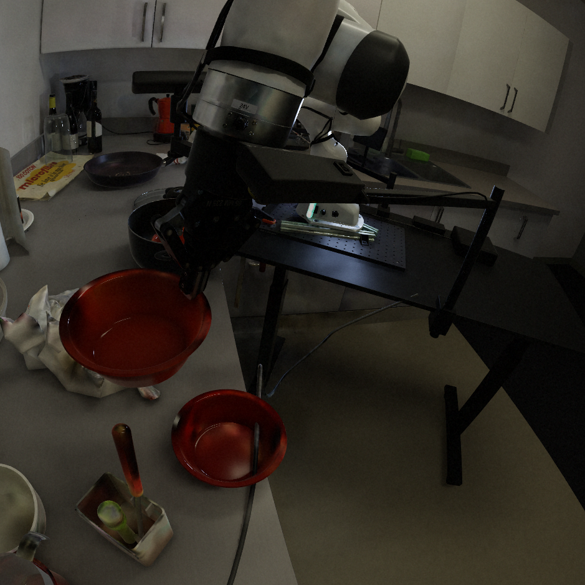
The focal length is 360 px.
Range to the dark frying pan at pixel (102, 167), in centimeters? A rough figure will do. Spell it out.
Answer:
One hundred twenty-six centimetres.
Range to the red bowl at pixel (146, 331), in centimeters? A rough figure will do. Spell it out.
Answer:
Thirty-nine centimetres.
I need the actual distance from the red bowl at pixel (146, 331) to the cabinet door at pixel (102, 7), not the on-screen one. Use centimeters. A rough figure will do. Spell it out.
Answer:
One hundred fifty-nine centimetres.
Which is more close to camera, the spot at pixel (514, 256) or the spot at pixel (385, 304)?
Answer:
The spot at pixel (514, 256).
As seen in the photo, which lies farther from the camera: the spot at pixel (268, 415) or the cabinet door at pixel (102, 7)?
Answer:
The cabinet door at pixel (102, 7).
